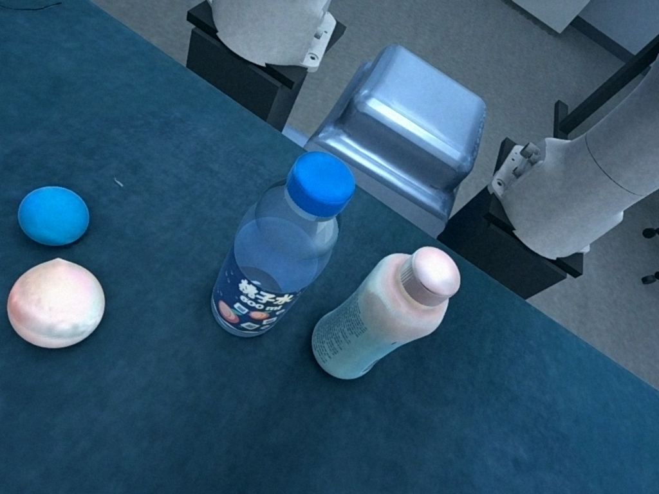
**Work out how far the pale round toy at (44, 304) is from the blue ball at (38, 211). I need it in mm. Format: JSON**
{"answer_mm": 90}

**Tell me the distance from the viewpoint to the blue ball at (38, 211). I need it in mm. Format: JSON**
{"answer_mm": 345}

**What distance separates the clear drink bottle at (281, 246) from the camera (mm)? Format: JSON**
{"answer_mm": 275}

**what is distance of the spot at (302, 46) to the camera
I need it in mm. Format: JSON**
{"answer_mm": 598}

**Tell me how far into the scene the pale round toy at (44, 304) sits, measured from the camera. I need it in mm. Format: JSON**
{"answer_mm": 299}

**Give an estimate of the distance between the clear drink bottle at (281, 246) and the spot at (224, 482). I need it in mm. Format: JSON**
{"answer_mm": 203}

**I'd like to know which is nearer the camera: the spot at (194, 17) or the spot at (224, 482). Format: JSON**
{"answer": "spot at (224, 482)"}

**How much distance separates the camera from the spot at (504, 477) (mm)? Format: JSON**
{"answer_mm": 438}

